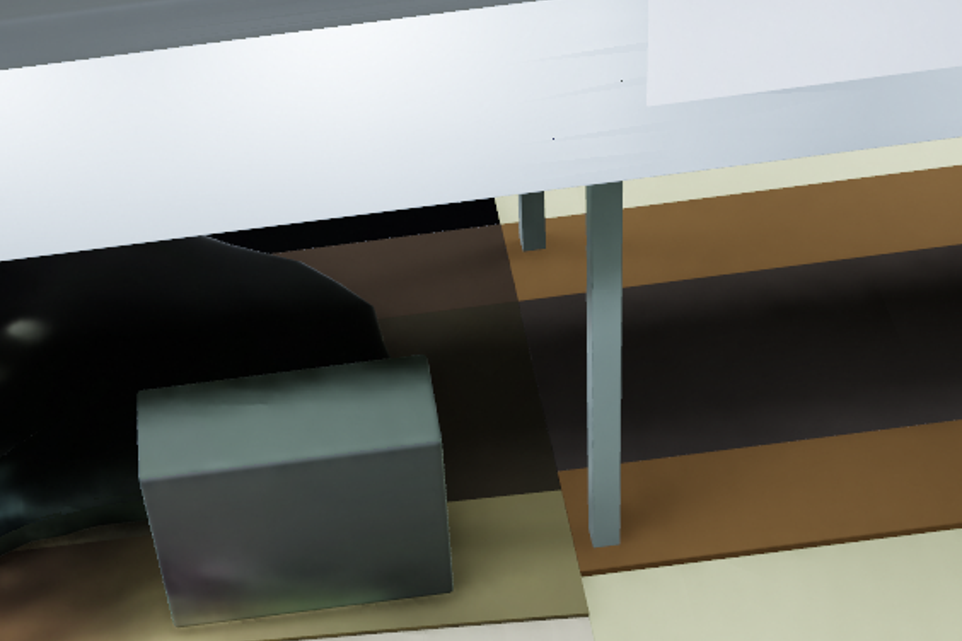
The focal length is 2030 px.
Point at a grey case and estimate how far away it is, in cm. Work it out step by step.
Location: (328, 536)
Edge pixels: (147, 510), (444, 472)
Span in pixels = √((444 - 147)² + (510 - 472)²) = 299 px
Real span ≈ 30.8 cm
Distance = focal length × real span / span in pixels = 2030 × 30.8 / 299 = 209.1 cm
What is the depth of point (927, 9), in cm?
167.4
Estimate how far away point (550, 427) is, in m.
2.389
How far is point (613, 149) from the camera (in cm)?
174.9
